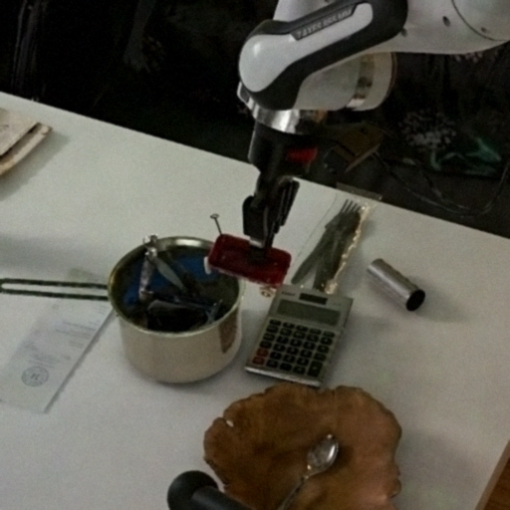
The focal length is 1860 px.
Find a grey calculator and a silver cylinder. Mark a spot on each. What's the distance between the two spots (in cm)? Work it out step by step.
Grey calculator: pixel (303, 355), depth ≈ 235.0 cm
Silver cylinder: pixel (408, 297), depth ≈ 240.0 cm
Offset in the image plane ≈ 15.6 cm
Depth offset = 240.0 - 235.0 = 5.0 cm
Straight-line distance = √(offset in the image plane² + depth offset²) = √(15.6² + 5.0²) = 16.4 cm
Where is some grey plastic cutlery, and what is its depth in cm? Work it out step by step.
Position in the image: (352, 208)
Edges: (313, 230), (356, 250)
Span in the image = √((356 - 313)² + (250 - 230)²) = 47 px
Physical span ≈ 6.6 cm
Distance = focal length × physical span / span in the image = 1860 × 6.6 / 47 = 261.2 cm
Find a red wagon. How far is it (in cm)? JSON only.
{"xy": [228, 252], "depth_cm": 227.7}
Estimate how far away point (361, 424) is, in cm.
224.2
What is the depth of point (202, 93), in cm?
304.8
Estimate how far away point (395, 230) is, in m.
2.54
